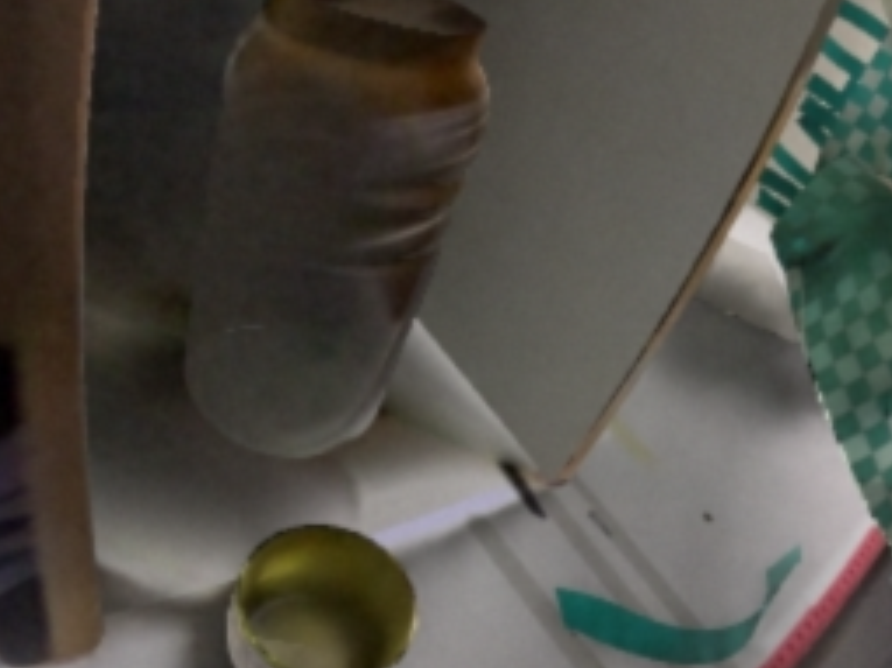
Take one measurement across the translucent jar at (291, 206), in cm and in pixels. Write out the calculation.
Real span ~ 7.8 cm
Opposite edges: (206, 185), (442, 244)
Span in pixels = sqrt((442 - 206)**2 + (244 - 185)**2) = 243 px
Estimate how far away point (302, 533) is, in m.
0.20
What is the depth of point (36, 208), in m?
0.09
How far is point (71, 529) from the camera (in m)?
0.13
